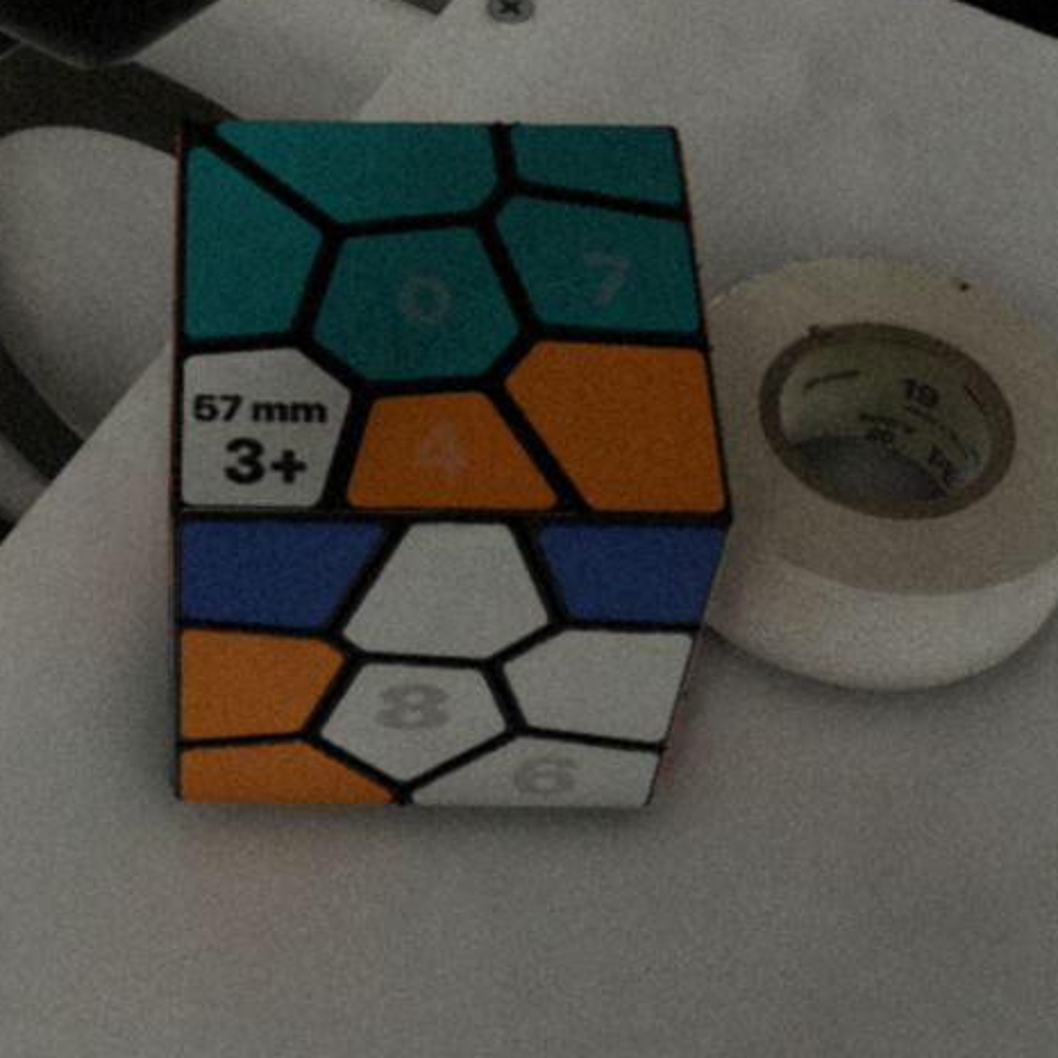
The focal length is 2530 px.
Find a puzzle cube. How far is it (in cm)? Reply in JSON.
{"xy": [491, 400], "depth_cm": 26.4}
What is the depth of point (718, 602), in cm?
31.2
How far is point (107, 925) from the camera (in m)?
0.292
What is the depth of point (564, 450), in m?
0.260
